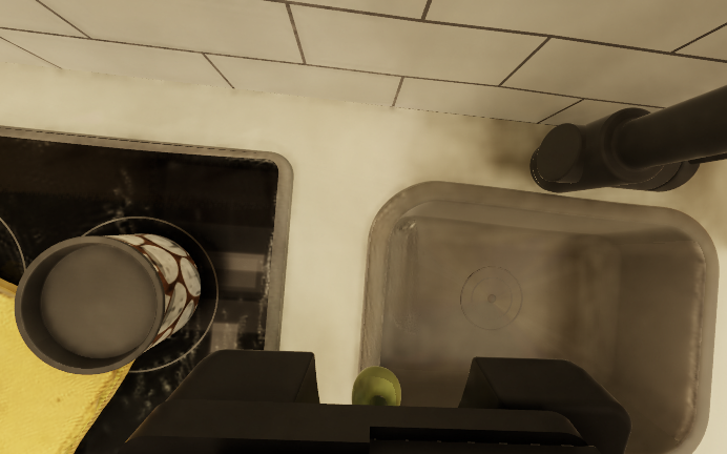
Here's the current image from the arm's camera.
The estimated distance from the round container at (152, 287) to the spot at (205, 100) is 11.1 cm.
Measured from the camera, the spot at (475, 261) is 23.9 cm away.
Taking depth into account, the spot at (189, 254) and the spot at (406, 136) are 15.1 cm apart.
The range offset of the spot at (205, 100) beyond the spot at (686, 25) is 7.8 cm.
The camera is separated from the round container at (152, 287) by 13.3 cm.
